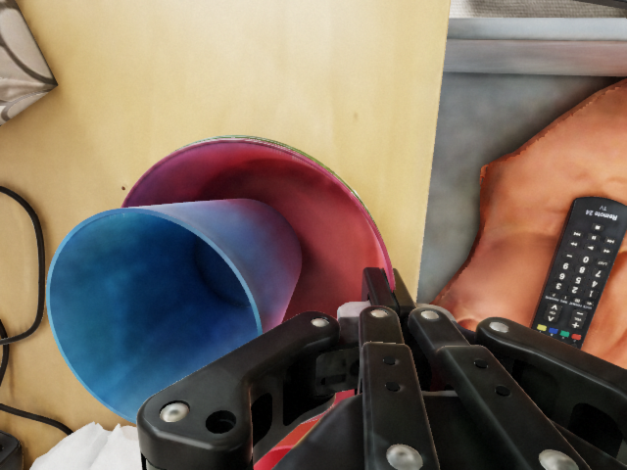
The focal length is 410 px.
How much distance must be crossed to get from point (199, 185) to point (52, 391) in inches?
10.28

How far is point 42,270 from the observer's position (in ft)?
0.980

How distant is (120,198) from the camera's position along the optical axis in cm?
27.5

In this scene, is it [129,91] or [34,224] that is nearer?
[129,91]

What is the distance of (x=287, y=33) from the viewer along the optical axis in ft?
0.738

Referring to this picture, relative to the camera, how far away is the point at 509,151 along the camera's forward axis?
0.417 m

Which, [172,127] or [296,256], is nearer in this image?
[296,256]

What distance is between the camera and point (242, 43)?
0.232m

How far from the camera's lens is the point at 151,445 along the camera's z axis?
0.077m

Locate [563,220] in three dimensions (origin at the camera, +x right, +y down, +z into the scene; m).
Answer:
(0.246, -0.014, 0.403)

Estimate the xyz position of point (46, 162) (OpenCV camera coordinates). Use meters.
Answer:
(-0.184, -0.050, 0.282)

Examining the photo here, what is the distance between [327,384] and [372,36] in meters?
0.179

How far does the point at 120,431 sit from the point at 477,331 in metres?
0.301

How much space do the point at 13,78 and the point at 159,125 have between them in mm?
82

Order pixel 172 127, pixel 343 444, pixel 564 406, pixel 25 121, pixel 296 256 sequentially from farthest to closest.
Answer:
pixel 25 121
pixel 172 127
pixel 296 256
pixel 564 406
pixel 343 444

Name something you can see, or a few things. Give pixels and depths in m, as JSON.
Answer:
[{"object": "black remote control", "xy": [603, 224], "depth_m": 0.384}, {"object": "black power cord", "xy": [41, 246], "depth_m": 0.294}]

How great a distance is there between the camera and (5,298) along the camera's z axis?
0.322 metres

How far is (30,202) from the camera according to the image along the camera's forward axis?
29.4 centimetres
